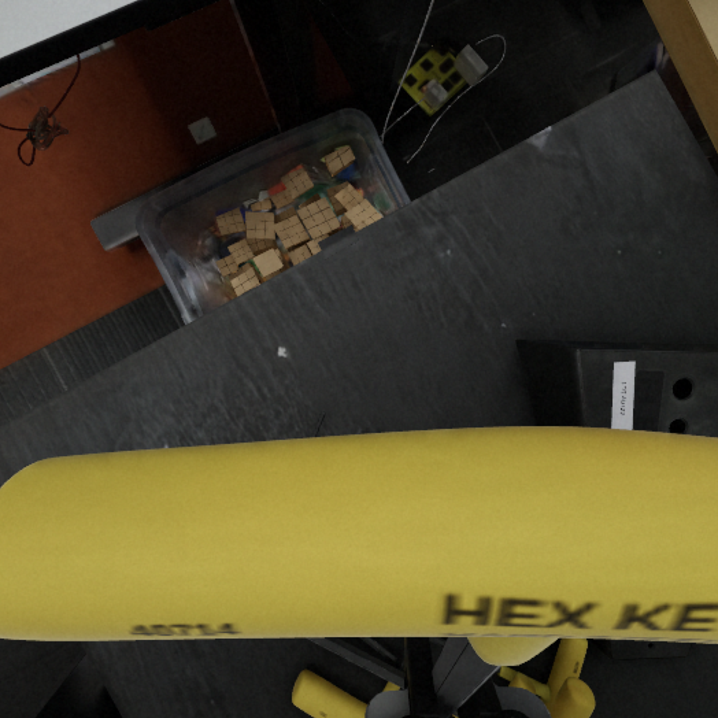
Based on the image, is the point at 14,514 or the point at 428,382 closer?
the point at 14,514

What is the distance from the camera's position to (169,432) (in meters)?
0.269

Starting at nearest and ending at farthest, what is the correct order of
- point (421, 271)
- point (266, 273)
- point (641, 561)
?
1. point (641, 561)
2. point (421, 271)
3. point (266, 273)

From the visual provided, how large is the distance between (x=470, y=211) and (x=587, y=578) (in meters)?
0.253

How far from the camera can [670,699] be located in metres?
0.301

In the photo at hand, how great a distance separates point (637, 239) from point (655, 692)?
0.960 feet

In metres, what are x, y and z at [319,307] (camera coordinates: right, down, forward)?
(-0.023, -0.041, 0.261)

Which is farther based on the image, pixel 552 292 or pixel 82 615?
pixel 552 292

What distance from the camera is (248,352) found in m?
0.264

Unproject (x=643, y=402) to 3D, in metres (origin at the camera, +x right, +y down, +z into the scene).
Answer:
(0.160, 0.016, 0.231)

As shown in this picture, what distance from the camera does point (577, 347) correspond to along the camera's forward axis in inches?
8.77

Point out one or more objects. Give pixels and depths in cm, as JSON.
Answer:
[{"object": "medium yellow hex key", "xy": [337, 711], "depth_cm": 27.9}]

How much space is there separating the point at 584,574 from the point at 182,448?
4.4cm

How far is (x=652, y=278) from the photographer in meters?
0.263

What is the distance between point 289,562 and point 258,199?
35.81 inches

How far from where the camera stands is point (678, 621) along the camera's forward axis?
40mm

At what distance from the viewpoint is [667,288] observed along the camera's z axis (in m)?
0.264

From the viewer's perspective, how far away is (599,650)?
0.970ft
